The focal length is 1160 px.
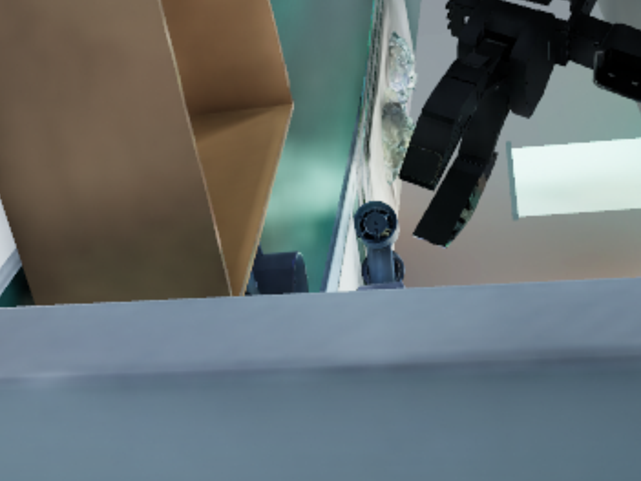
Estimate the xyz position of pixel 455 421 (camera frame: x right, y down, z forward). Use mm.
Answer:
(35, 46, 299)

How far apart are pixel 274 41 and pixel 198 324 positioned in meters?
0.344

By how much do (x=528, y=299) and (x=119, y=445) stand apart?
0.118 m

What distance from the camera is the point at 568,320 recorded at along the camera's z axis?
12.01 inches

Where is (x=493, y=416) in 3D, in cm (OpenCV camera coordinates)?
(4.4, 4.5, 29.6)

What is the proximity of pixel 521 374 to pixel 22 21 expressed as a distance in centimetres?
23.5

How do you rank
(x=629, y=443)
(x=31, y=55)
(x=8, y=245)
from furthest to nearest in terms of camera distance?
1. (x=8, y=245)
2. (x=31, y=55)
3. (x=629, y=443)

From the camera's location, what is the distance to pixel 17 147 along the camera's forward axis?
0.450 m

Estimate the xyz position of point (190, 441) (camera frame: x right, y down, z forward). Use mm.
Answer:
(-35, 54, 312)

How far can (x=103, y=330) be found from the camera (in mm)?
330

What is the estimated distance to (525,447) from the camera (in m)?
0.300

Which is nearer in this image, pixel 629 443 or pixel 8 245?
pixel 629 443

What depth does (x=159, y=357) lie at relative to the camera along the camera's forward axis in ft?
1.026

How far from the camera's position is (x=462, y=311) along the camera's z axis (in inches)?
12.43

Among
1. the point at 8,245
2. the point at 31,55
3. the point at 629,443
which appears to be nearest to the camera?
the point at 629,443

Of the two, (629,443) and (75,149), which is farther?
(75,149)

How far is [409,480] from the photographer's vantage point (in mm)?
309

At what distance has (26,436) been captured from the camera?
0.317 metres

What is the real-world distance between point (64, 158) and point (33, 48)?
0.152ft

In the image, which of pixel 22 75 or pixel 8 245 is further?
pixel 8 245

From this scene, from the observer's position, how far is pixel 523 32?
2.781 feet

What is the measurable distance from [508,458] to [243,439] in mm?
70

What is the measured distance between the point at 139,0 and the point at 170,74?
3.0 centimetres
